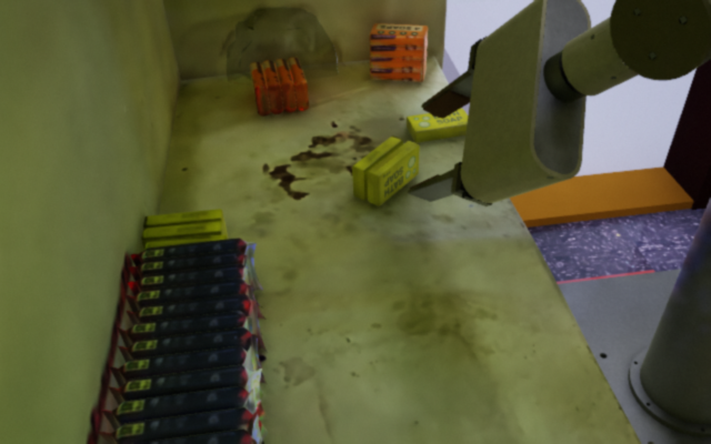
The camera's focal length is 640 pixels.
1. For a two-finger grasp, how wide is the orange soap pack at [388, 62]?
0.071m.
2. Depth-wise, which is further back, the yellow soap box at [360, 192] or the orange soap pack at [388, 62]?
The orange soap pack.
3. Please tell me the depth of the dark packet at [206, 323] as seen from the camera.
0.444m.
